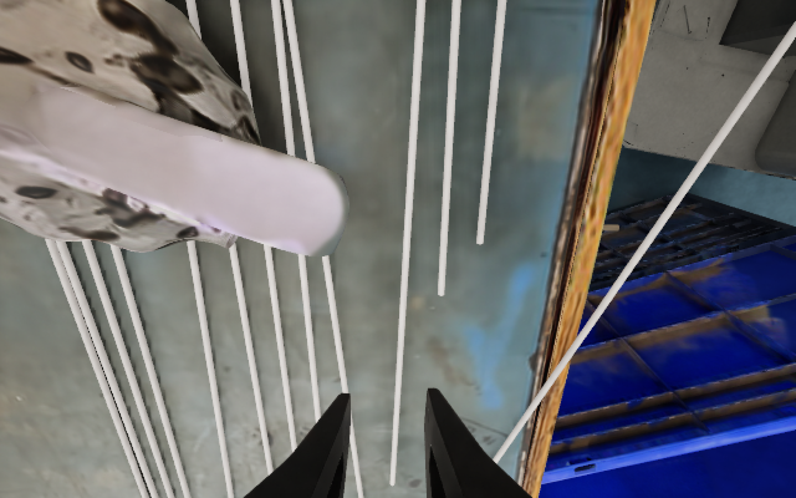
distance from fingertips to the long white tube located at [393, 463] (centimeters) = 9
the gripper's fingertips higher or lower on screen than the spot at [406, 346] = lower
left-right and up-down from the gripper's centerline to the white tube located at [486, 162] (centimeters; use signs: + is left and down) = (-3, -6)
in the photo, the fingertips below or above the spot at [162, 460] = above
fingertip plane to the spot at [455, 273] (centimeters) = 4
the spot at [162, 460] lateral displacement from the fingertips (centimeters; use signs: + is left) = 11
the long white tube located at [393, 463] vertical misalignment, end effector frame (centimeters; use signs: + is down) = 8
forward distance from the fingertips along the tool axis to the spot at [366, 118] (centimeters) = 4
